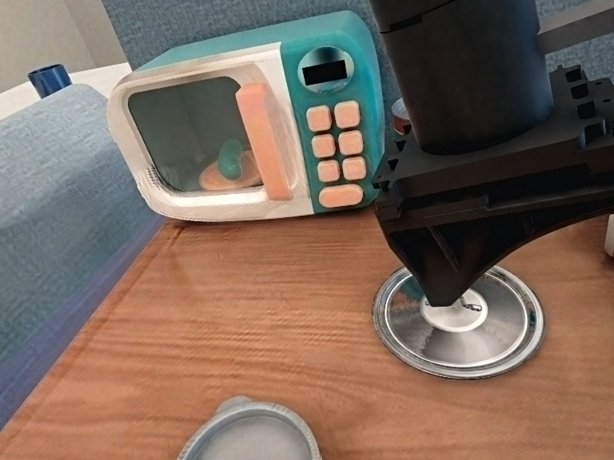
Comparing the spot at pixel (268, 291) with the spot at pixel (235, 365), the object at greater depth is the spot at pixel (268, 291).
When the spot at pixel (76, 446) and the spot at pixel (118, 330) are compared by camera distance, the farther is the spot at pixel (118, 330).
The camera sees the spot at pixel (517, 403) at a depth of 0.202 metres.
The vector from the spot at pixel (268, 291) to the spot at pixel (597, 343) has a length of 0.206 metres.
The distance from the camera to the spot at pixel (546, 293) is 0.253 metres.
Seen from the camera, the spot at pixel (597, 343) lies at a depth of 0.220 metres.
